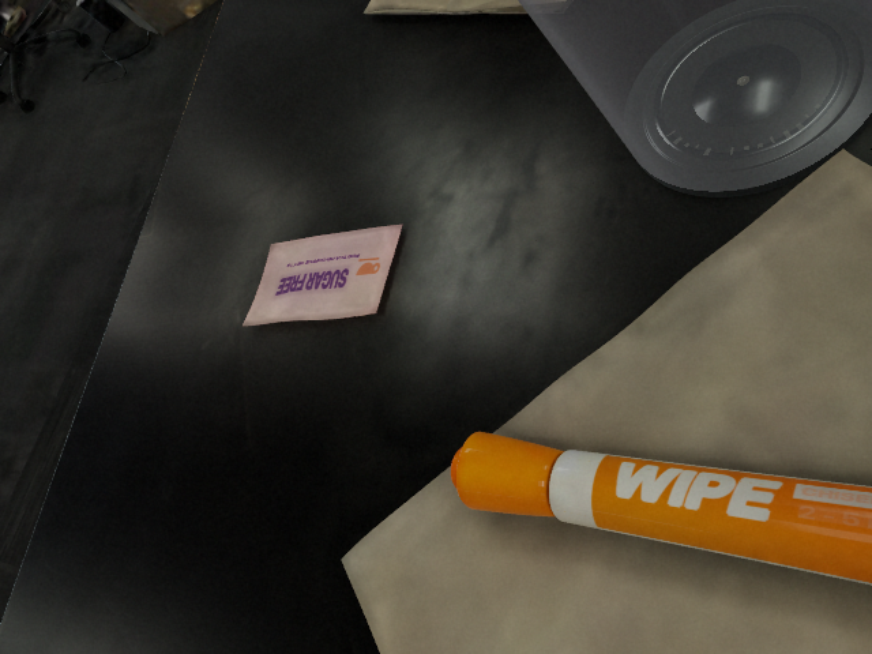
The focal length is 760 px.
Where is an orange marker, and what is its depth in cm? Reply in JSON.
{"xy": [767, 532], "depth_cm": 13.9}
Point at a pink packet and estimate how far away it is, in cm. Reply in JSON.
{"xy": [294, 266], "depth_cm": 27.4}
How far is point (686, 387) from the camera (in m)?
0.177
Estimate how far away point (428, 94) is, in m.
0.284
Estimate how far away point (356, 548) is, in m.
0.202
